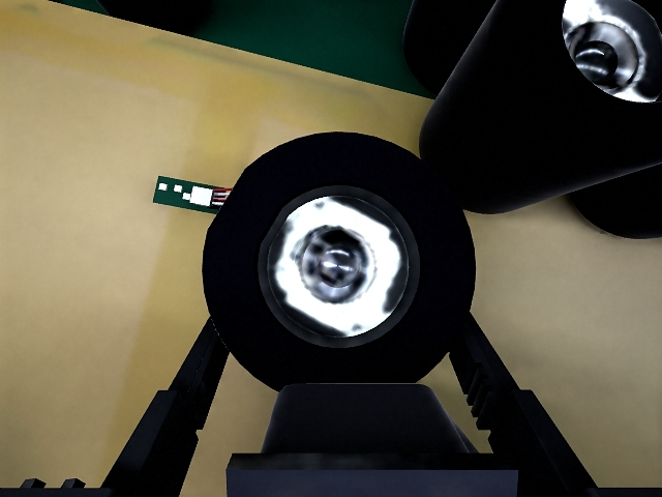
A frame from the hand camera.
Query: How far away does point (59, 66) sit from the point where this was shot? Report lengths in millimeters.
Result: Roughly 211 mm.
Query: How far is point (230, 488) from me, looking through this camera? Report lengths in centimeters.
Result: 2.9 cm or so.
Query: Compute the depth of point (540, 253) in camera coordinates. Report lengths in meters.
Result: 0.203 m.
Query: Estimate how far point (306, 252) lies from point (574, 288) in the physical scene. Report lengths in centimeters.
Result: 18.8 cm or so.
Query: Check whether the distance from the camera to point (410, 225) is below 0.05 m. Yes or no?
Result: no
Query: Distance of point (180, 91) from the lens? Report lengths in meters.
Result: About 0.210 m from the camera.
